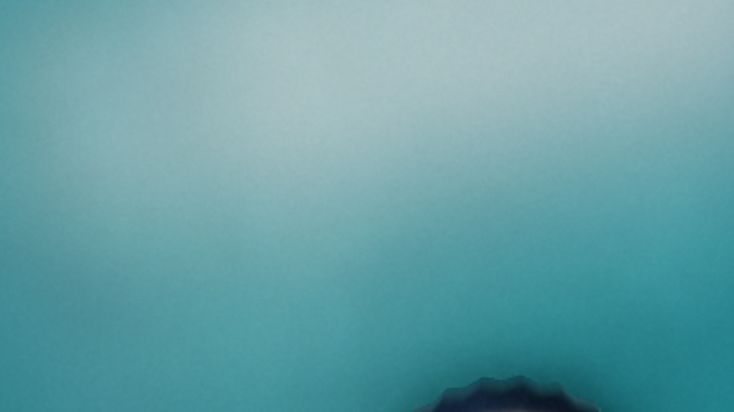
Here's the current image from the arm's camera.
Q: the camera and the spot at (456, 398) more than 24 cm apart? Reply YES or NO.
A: NO
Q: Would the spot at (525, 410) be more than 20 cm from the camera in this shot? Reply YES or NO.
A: NO
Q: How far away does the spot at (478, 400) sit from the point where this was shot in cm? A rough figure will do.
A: around 12 cm
